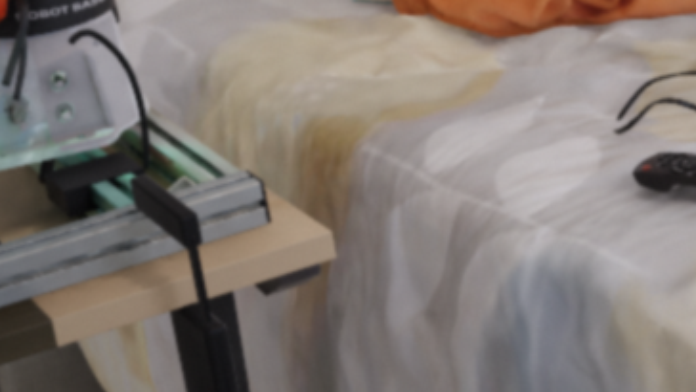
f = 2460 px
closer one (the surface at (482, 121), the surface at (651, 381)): surface at (651, 381)
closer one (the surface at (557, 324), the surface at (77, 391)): surface at (557, 324)
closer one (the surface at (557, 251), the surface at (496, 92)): surface at (557, 251)
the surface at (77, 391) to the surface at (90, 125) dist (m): 1.29
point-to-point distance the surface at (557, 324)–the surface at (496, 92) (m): 0.44
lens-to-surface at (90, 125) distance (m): 2.22
